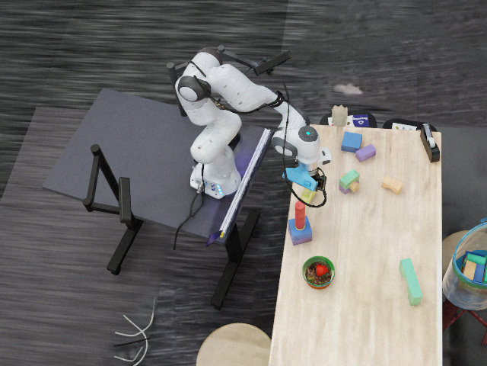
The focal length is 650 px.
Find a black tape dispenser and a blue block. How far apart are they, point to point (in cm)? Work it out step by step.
Black tape dispenser: at (428, 142), depth ≈ 265.6 cm
Blue block: at (351, 139), depth ≈ 271.7 cm
Difference in the image plane ≈ 30.6 cm
Depth difference = 271.7 - 265.6 = 6.1 cm
Straight-line distance = √(difference in the image plane² + depth difference²) = √(30.6² + 6.1²) = 31.2 cm
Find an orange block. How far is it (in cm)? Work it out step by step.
Position in the image: (396, 188)
Edges: (382, 180), (401, 189)
Span in pixels = √((401 - 382)² + (189 - 180)²) = 21 px
Actual span ≈ 8.4 cm
Distance from the camera = focal length × actual span / span in pixels = 650 × 8.4 / 21 = 260.0 cm
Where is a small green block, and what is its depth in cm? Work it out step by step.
Position in the image: (344, 184)
Edges: (340, 185), (357, 172)
Span in pixels = √((357 - 340)² + (185 - 172)²) = 21 px
Actual span ≈ 8.4 cm
Distance from the camera = focal length × actual span / span in pixels = 650 × 8.4 / 21 = 260.0 cm
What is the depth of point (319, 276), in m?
2.396
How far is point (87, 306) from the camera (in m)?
3.554
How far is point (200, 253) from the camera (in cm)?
365.4
